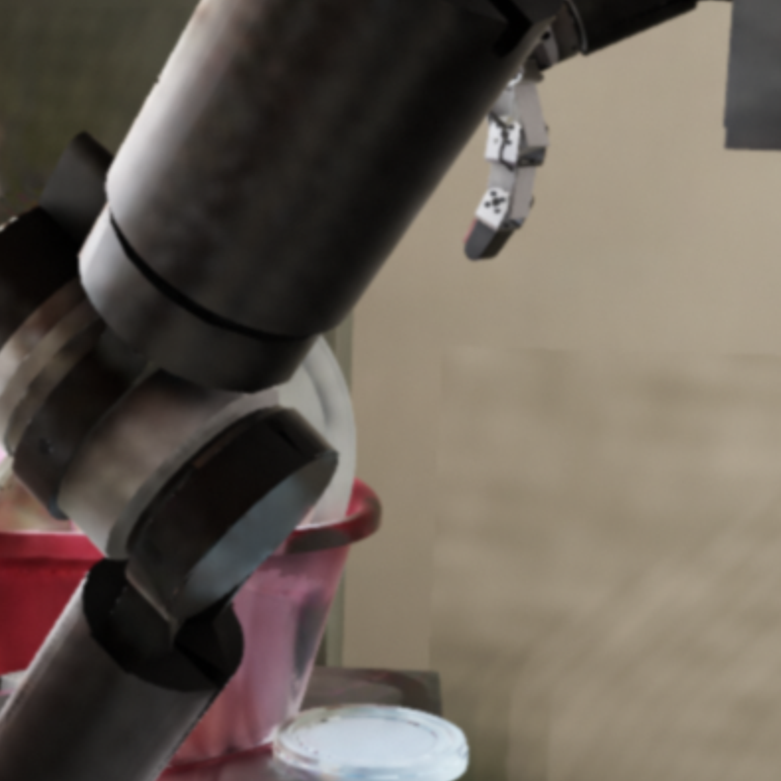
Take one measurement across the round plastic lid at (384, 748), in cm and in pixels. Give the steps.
Physical size ≈ 15.4 cm
Edge pixels: (273, 748), (468, 748)
Apparent size = 468 - 273 = 195 px
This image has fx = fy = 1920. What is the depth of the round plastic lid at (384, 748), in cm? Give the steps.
Depth = focal length · physical size / apparent size = 1920 · 15.4 / 195 = 151.6 cm
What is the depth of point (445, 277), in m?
2.791
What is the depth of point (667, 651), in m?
2.880
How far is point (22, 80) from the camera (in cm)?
177.6
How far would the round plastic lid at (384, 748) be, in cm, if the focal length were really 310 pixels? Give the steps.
Depth = focal length · physical size / apparent size = 310 · 15.4 / 195 = 24.5 cm
